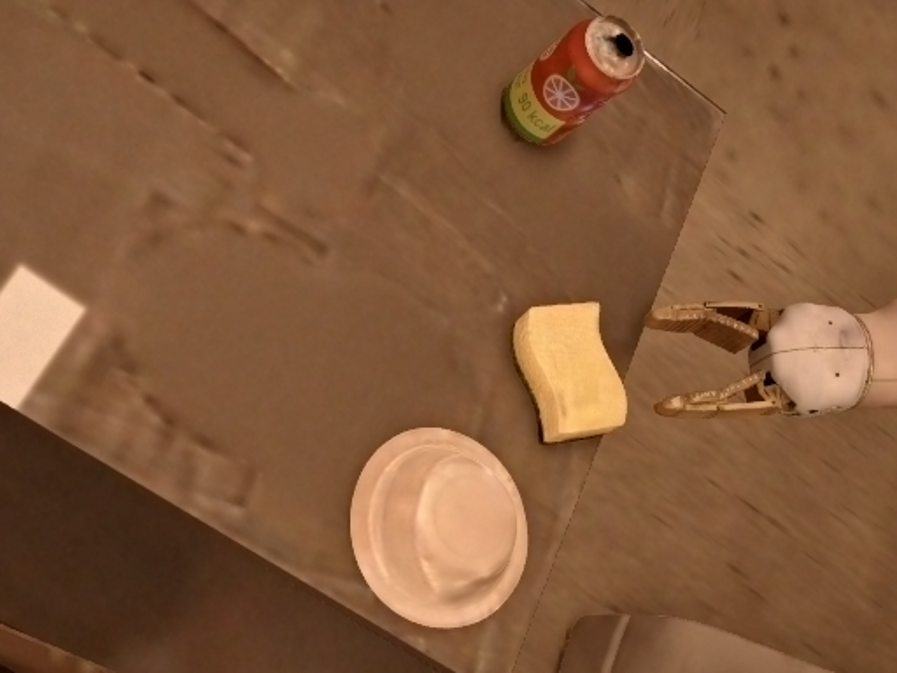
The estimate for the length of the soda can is 126 mm.
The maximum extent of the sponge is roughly 110 mm.
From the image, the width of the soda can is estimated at 63 mm.
